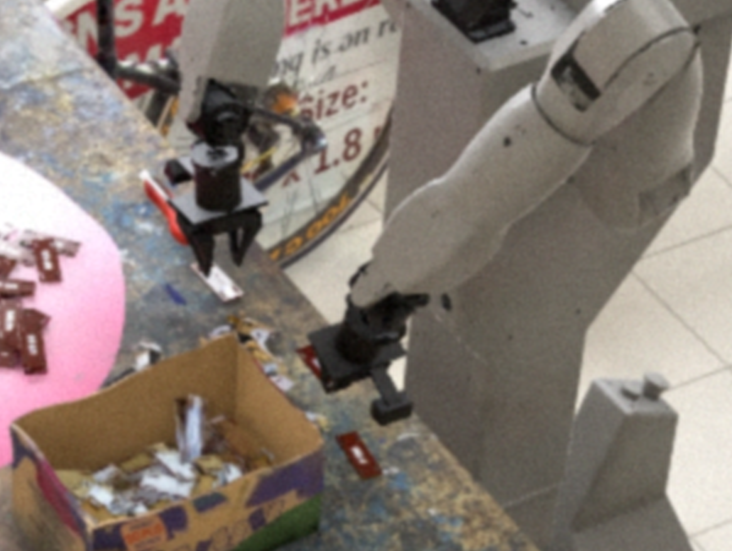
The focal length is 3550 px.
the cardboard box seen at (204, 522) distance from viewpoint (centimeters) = 400
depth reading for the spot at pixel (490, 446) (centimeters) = 463
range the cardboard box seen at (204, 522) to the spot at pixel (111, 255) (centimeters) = 61
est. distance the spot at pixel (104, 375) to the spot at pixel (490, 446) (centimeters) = 57
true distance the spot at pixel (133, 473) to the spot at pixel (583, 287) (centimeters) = 69
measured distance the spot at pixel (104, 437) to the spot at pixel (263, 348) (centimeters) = 31
